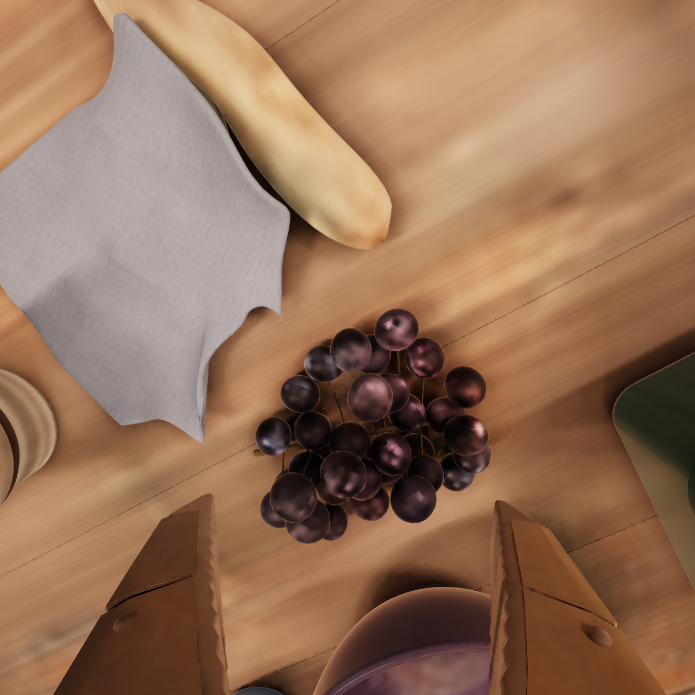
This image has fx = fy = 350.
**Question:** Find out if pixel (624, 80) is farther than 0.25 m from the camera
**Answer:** Nope

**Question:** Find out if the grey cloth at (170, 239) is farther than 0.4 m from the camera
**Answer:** Nope

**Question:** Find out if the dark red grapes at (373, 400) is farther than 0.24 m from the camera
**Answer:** Nope

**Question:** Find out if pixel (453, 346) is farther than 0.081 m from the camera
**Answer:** Yep

